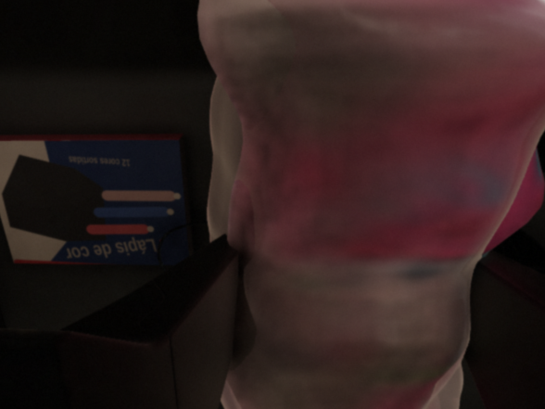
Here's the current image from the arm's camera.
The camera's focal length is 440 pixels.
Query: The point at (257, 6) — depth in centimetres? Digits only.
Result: 6.2
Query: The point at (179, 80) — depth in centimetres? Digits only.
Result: 24.4
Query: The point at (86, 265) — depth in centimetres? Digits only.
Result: 29.9
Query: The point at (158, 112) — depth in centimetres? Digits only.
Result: 25.3
